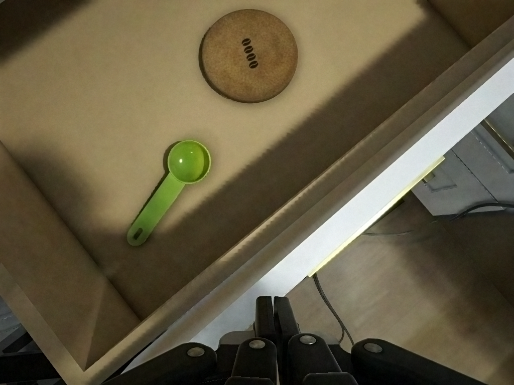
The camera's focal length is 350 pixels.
### Which side would I find the green measuring spoon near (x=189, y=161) on relative to my fingers, left or right?
left

### How far are the tips of the gripper jaws from the brown lid (mm)?
282 mm

### How far past the fingertips, in the pointing direction, is the green measuring spoon (mm)?
197 mm

